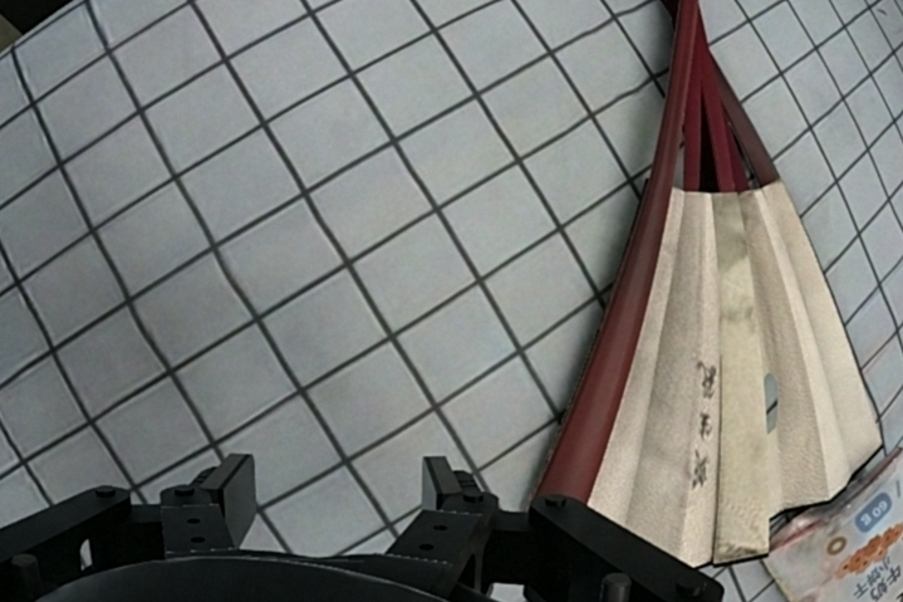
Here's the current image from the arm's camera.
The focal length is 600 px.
> Looking through the wrist camera, do I go up or down to face the folding paper fan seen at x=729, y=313 head-on?
up
> What two moves in the plane normal to the approach direction would put the TCP in line with the white snack bag seen at x=843, y=578?
right: 29.5cm, then down: 12.1cm
> Checking alignment with point x=231, y=72: does the arm go left or right?
left
> Quick one: in the hand's frame, is point x=837, y=45 up or down from the tool line, and how far?
up: 21.8cm
